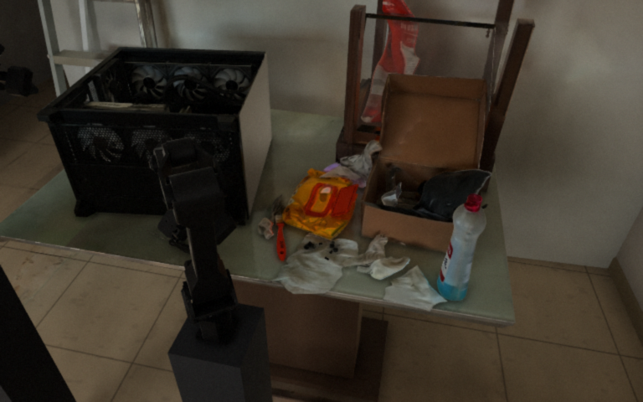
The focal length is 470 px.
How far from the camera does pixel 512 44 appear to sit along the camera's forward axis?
104.3 cm

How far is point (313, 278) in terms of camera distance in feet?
3.314

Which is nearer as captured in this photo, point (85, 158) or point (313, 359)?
point (85, 158)

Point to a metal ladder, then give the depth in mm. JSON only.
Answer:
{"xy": [54, 59], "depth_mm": 1853}

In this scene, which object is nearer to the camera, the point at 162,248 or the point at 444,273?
the point at 444,273

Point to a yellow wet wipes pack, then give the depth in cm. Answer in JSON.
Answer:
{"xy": [324, 203], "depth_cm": 117.7}

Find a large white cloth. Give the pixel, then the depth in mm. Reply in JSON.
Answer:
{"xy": [323, 277], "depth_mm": 1013}

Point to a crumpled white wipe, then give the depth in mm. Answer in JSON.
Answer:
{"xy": [387, 270], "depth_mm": 1011}

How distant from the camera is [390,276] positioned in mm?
1026

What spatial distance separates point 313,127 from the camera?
1.555 meters

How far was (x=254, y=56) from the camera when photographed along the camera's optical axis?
4.394 ft

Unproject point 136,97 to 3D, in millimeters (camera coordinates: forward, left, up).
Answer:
(1152, 448, 251)

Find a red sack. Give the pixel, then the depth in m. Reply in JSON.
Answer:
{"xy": [401, 7], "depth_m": 1.432}

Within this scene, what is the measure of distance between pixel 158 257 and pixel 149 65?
0.575 metres

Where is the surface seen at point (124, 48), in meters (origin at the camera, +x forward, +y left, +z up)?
(1.342, 0.558, 0.432)

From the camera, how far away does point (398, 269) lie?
100.8 cm

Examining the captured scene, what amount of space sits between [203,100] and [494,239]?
0.879 metres

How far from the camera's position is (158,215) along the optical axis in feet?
3.880

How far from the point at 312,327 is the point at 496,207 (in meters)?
0.716

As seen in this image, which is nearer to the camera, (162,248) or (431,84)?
(162,248)

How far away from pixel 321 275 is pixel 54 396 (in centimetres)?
88.1

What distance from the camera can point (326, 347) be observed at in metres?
1.620

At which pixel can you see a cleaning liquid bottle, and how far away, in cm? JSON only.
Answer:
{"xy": [470, 225], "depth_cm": 85.4}
